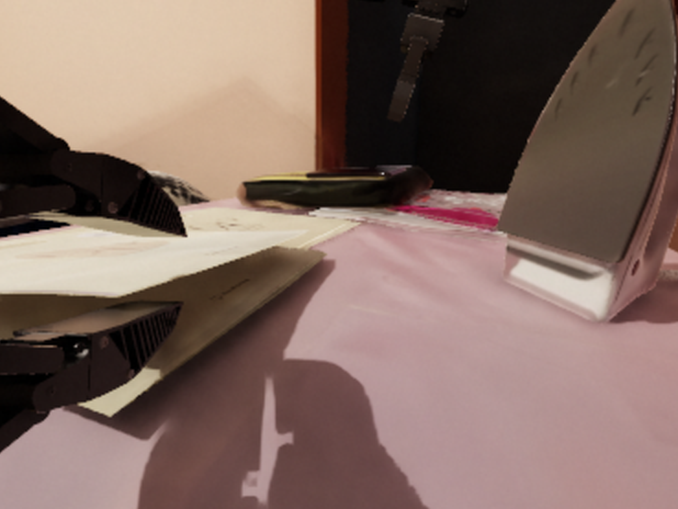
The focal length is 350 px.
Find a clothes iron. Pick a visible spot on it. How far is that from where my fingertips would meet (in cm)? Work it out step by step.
Where the fingertips would meet: at (159, 269), depth: about 17.9 cm
Clothes iron: at (561, 239), depth: about 27.3 cm
Ahead = object depth - fingertip depth = 27.3 - 17.9 = 9.4 cm
Right of the fingertips: about 26.9 cm
Down from the fingertips: about -1.4 cm
Total distance = sqrt(ahead^2 + right^2 + down^2) = sqrt(9.4^2 + 26.9^2 + (-1.4)^2) = 28.5 cm
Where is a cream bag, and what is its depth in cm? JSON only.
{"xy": [28, 276], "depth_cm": 20.4}
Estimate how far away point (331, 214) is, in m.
0.631
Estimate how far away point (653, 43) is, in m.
0.239
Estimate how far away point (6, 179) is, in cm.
10.2
